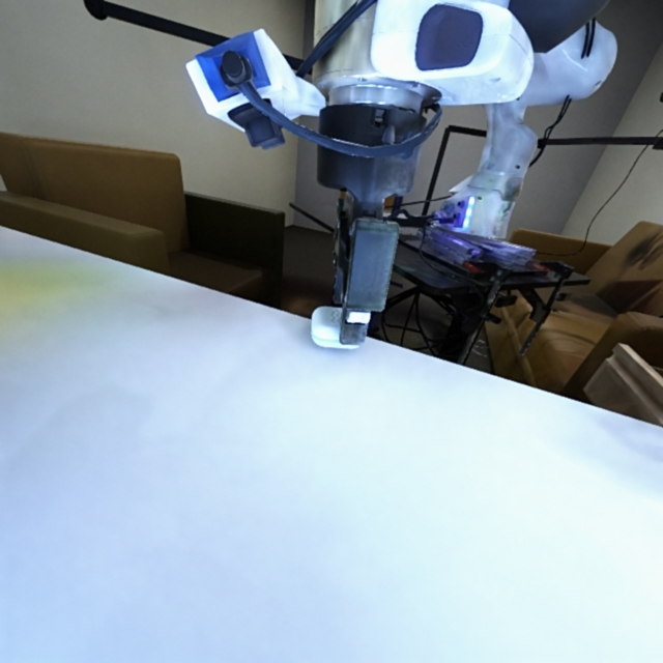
What's the depth of point (600, 76) in this frame (centimeters)?
=> 52.5 centimetres.
Is point (528, 151) more distant from the camera than 100 centimetres? Write 1 for yes and 0 for no.
=> 0
Tell me if point (512, 541) is farther away than point (538, 345). Write 1 for yes and 0 for no.
=> 0
Depth-wise, how much farther is point (422, 420) than point (127, 511) (centimeters)?
=> 7.0 centimetres.
Point (426, 382) — depth (centimeters)?
=> 23.1 centimetres.
Determine the distance from point (600, 76) to point (528, 151). I need it in centimeters.
=> 14.2 centimetres.
